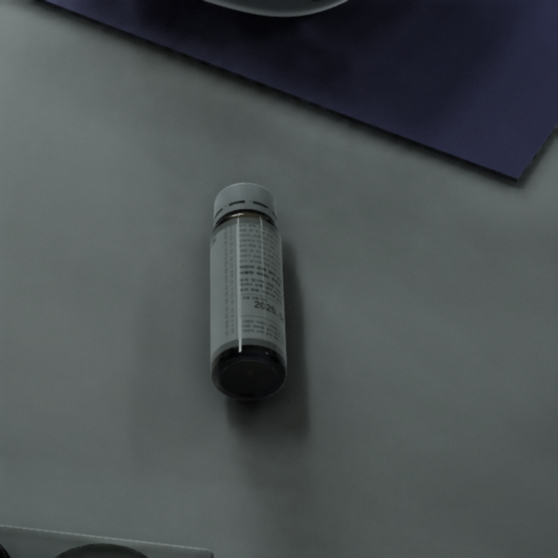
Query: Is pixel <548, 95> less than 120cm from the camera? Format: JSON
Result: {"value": true}
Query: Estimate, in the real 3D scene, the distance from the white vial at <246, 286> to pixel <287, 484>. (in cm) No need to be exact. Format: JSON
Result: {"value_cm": 7}
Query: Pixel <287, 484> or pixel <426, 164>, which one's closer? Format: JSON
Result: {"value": "pixel <287, 484>"}
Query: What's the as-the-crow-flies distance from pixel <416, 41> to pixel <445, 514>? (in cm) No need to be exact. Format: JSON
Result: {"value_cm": 22}
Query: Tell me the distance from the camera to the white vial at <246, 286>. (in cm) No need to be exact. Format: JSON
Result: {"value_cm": 53}
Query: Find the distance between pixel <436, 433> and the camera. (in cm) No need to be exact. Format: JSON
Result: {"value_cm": 52}
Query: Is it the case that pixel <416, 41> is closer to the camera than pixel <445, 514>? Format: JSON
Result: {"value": false}
